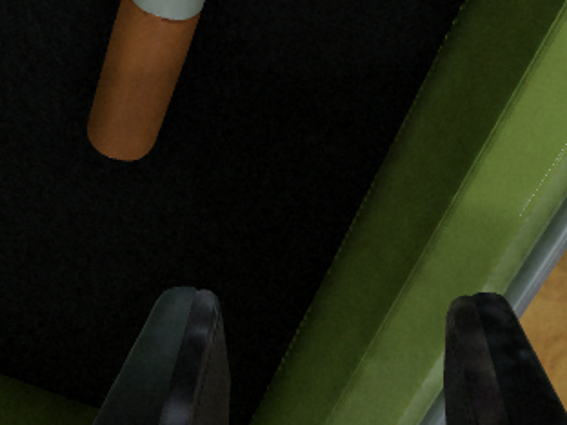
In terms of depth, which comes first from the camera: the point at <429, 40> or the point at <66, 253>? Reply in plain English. Between the point at <429, 40> and the point at <66, 253>, the lens is nearest to the point at <429, 40>.
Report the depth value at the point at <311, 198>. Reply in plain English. The distance between the lens and the point at <311, 198> is 8.4 in.
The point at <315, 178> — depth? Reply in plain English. The depth of the point at <315, 178> is 8.3 in.
